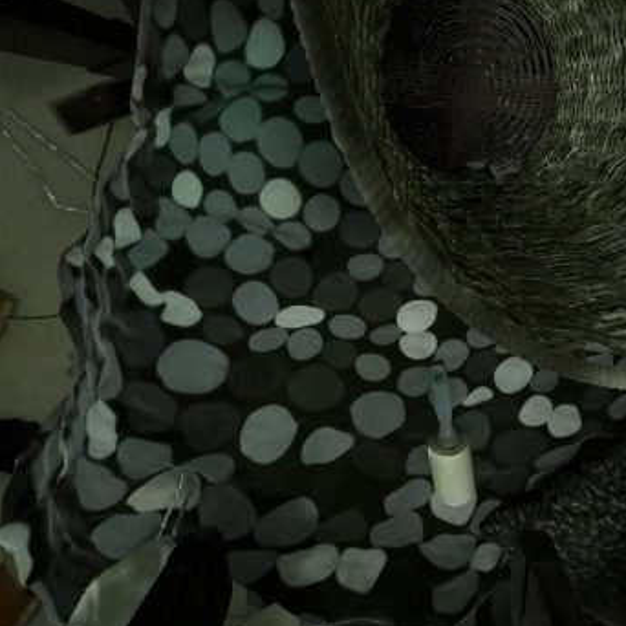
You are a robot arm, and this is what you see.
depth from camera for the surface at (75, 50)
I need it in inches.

21.8 inches.

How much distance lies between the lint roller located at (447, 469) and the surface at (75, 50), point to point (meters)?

0.772 meters.

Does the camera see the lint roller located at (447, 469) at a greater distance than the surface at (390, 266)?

Yes.

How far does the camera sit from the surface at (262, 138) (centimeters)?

34.8 centimeters.

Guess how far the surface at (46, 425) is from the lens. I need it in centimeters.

88.9 centimeters.

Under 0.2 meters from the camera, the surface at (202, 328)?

No.

